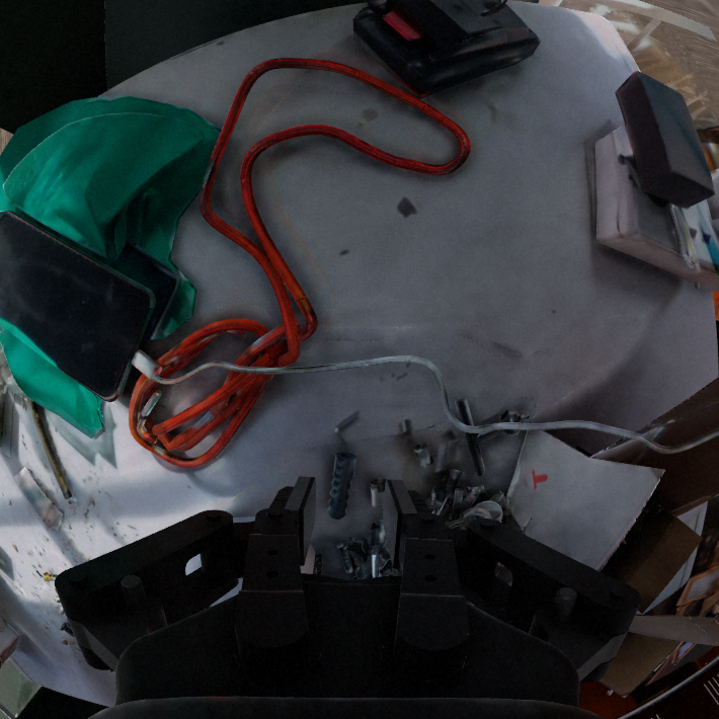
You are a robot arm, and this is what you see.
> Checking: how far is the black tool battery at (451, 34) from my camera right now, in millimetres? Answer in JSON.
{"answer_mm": 143}
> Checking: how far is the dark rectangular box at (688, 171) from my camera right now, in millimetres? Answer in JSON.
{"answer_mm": 129}
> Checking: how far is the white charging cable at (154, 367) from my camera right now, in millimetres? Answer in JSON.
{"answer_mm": 183}
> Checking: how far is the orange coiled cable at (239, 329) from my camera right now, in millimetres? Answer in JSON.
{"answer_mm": 193}
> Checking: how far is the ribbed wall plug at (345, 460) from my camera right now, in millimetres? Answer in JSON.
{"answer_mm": 200}
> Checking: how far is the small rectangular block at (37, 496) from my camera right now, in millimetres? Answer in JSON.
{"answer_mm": 204}
